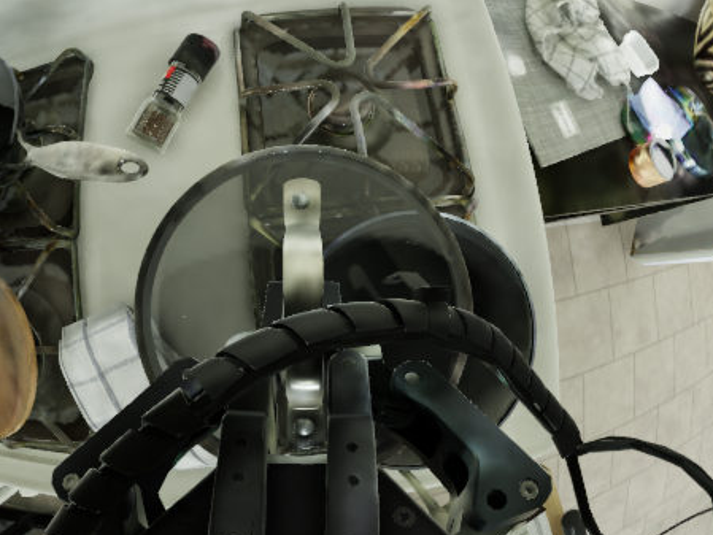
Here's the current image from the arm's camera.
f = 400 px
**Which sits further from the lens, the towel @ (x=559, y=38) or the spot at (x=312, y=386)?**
towel @ (x=559, y=38)

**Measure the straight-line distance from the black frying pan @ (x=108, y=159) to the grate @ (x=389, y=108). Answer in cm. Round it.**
24

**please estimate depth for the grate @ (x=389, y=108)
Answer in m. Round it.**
0.33

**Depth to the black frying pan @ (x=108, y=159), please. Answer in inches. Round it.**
9

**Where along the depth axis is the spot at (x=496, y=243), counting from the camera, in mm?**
248

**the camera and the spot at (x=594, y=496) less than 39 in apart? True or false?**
False.

